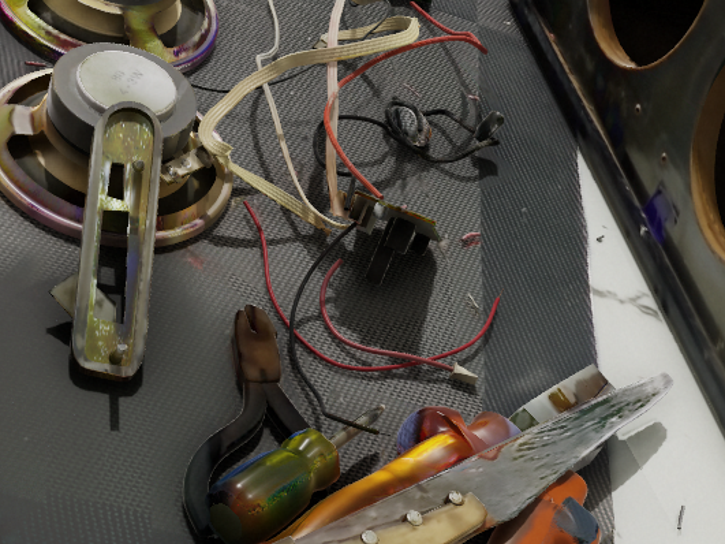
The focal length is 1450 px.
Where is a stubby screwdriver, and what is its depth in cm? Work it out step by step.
Location: (275, 480)
Opposite edges: (267, 452), (306, 507)
Size in pixels = sqrt((306 - 267)^2 + (507 - 452)^2) = 67 px
Actual size: about 2.0 cm
Depth = focal length * actual size / size in pixels = 1450 * 2.0 / 67 = 43.3 cm
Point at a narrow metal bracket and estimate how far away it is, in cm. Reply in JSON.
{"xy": [86, 305], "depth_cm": 45.4}
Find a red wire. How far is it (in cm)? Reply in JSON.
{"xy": [352, 170], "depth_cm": 50.5}
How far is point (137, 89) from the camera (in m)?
0.495
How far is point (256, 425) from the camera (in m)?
0.454
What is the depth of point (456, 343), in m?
0.517
